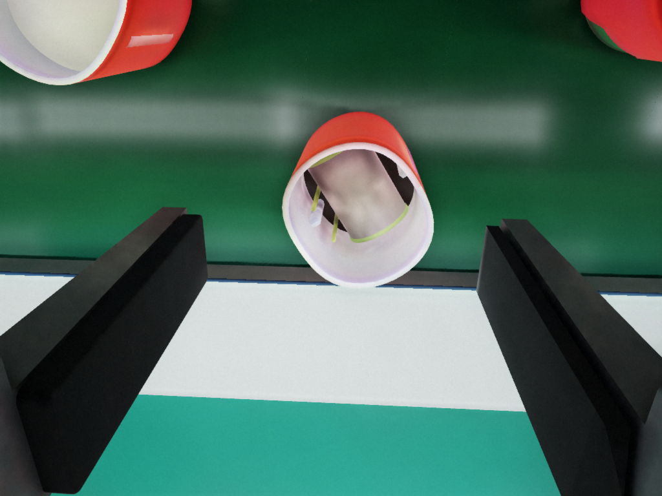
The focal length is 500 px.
Distance from the fingertips to the red case at (351, 222): 3.2 cm.
From the end effector fingertips to the surface at (17, 104) it is 10.0 cm.
The arm brings its fingertips to the surface at (600, 266) by translating the gripper 6.9 cm right, 2.6 cm down and 5.0 cm forward.
The forward offset of the surface at (4, 257) from the gripper's fingertips along the gripper's pointing direction is 5.0 cm.
